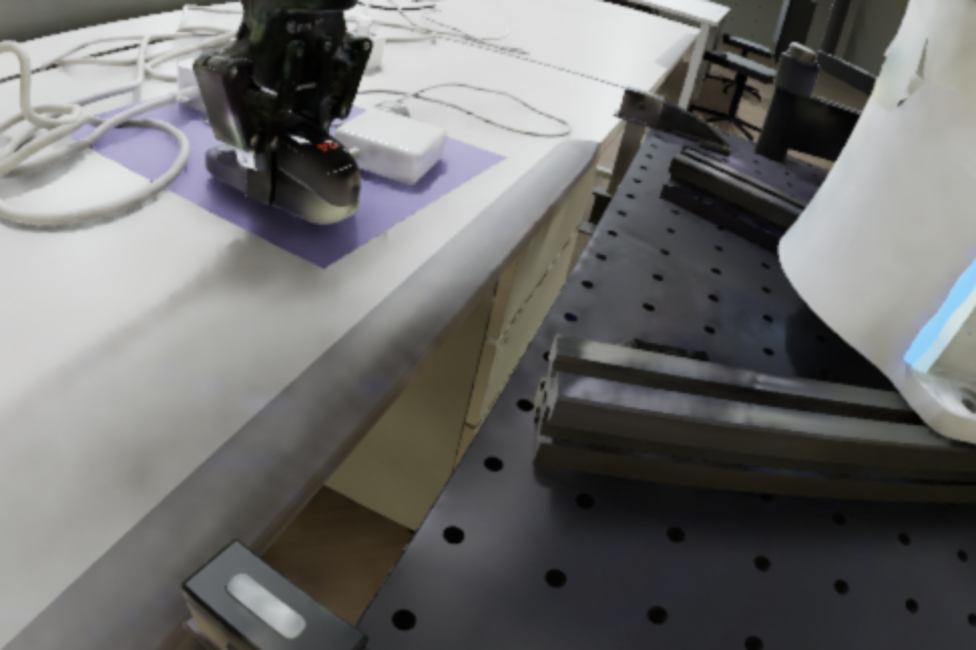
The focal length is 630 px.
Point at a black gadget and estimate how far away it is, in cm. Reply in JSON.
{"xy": [326, 191], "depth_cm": 36.7}
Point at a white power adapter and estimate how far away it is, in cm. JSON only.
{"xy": [384, 145], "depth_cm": 46.6}
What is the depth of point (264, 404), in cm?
25.8
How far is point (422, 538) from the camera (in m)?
0.155
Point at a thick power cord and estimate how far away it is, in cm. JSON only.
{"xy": [161, 57], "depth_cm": 66.3}
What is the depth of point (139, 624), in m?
0.161
